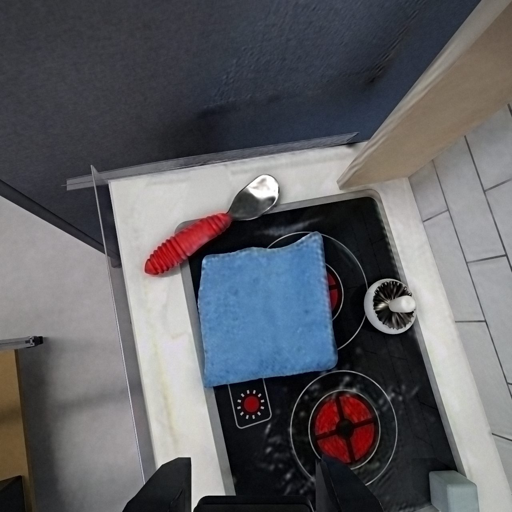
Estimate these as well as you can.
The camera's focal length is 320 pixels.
Does the direction the gripper faces take it within 3.7 centimetres of the blue cloth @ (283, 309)? Write 1 for yes and 0 for no.
0

Given the gripper's current pointing direction, how far ahead of the fingertips is the red handled utensil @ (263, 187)? Give it in centimeters.
14.1

How far is the red handled utensil laterally from where the fingertips are? Give it in centimeters. Count left as positive.
-0.7

